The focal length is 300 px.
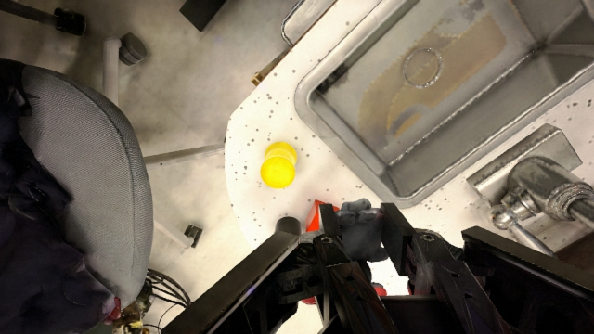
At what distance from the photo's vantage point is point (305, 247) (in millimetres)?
127

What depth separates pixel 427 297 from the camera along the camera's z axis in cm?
9.4

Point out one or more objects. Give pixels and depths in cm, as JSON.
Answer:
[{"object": "chair", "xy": [94, 223], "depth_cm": 46.6}, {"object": "tap lever", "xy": [509, 211], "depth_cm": 28.0}]

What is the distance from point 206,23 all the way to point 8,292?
0.655 metres

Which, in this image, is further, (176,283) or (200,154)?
(176,283)

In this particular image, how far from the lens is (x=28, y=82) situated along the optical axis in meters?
0.402

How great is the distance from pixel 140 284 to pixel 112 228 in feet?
0.486

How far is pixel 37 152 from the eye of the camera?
0.427 m

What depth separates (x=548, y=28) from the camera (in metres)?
0.298

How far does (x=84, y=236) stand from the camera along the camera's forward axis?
0.483 m

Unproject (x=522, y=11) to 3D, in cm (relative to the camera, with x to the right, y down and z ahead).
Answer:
(23.4, -16.2, 30.9)

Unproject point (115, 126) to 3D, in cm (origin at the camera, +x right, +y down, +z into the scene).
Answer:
(-25.9, -5.8, 42.3)

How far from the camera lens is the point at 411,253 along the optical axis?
124 mm

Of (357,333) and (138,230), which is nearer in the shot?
(357,333)

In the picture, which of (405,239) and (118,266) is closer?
(405,239)

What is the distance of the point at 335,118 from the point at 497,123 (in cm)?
16.5

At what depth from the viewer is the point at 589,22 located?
0.844 feet

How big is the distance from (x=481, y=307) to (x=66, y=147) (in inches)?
20.38
